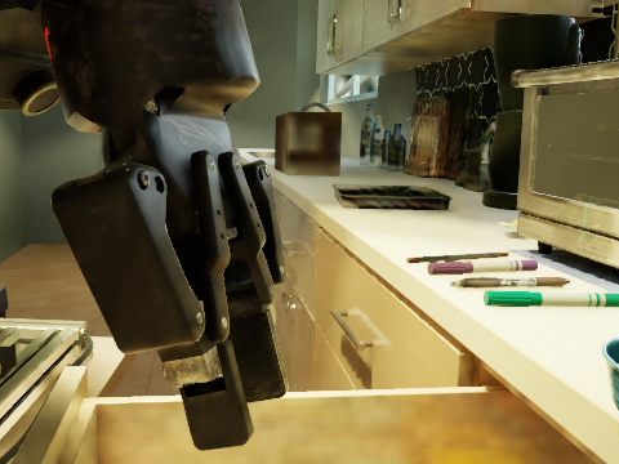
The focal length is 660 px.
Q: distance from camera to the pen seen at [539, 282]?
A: Close to 0.732 m.
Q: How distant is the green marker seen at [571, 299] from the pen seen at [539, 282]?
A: roughly 0.079 m
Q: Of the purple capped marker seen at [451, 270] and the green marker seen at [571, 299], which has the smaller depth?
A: The green marker is nearer.
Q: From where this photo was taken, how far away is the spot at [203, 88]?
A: About 0.226 m.
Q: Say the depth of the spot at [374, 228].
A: I'd say 1.139 m.
